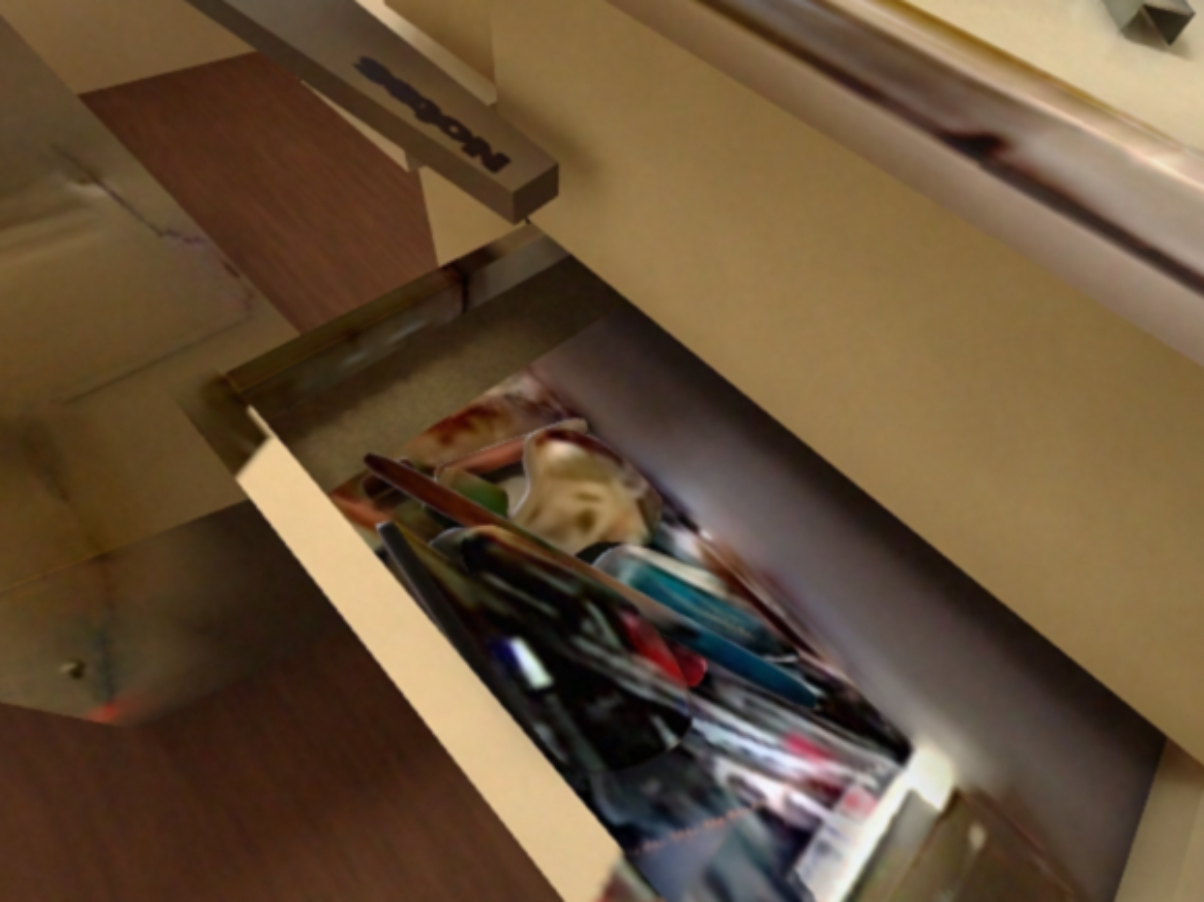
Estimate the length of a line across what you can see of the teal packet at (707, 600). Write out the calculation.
Real size ~ 7.4 cm
Edges: (611, 548), (798, 649)
Apparent size = sqrt((798 - 611)**2 + (649 - 548)**2) = 213 px
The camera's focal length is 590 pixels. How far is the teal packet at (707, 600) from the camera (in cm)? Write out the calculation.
Depth = focal length * real size / apparent size = 590 * 7.4 / 213 = 20.5 cm
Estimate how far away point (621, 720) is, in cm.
17.7
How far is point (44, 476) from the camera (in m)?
0.436
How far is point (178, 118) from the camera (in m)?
1.188
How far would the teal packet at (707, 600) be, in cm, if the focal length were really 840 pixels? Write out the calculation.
Depth = focal length * real size / apparent size = 840 * 7.4 / 213 = 29.2 cm
